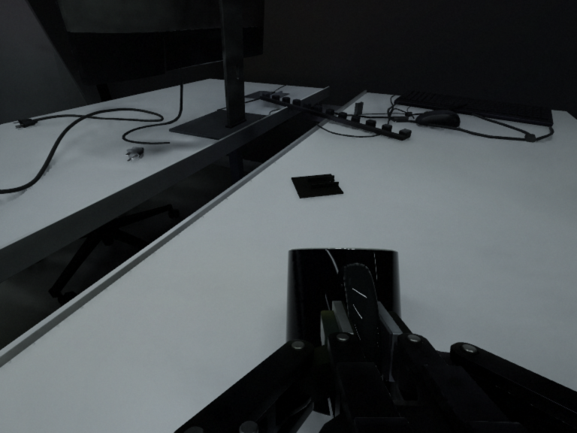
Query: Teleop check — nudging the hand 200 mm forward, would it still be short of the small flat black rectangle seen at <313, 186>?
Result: yes
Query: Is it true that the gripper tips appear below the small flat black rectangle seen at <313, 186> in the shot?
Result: yes
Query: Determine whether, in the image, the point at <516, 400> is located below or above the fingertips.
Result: below
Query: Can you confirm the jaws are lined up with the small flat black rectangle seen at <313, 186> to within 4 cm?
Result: no
